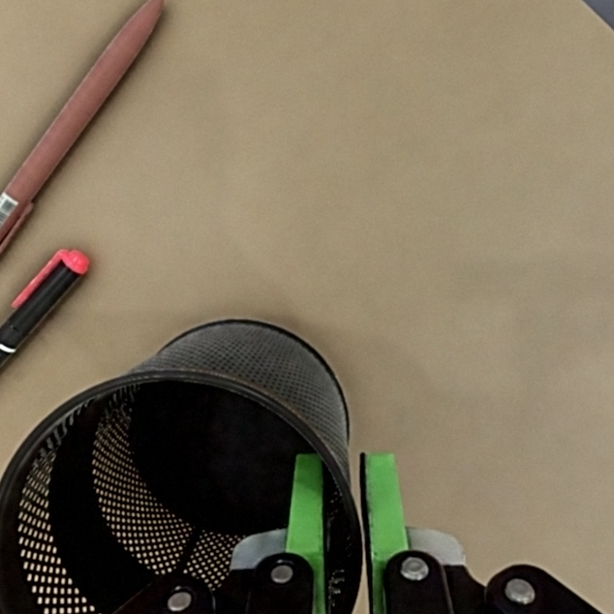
- Can you tell how far the black mesh pen holder seen at 280,402 is from the camera?
- Maybe 13.3 cm.
- What's the z-distance of the spot at 504,588 from the camera?
- Somewhere near 11.0 cm.
- Estimate the distance between the camera and the spot at 22,239.
- I'd estimate 26.4 cm.
- Please report the distance between the lens and the spot at 176,461.
- Approximately 23.4 cm.
- Please tell me the depth of the spot at 76,74 as seen from the camera.
- It's roughly 25.7 cm from the lens.
- What's the camera's distance to the spot at 142,408?
- I'd estimate 23.2 cm.
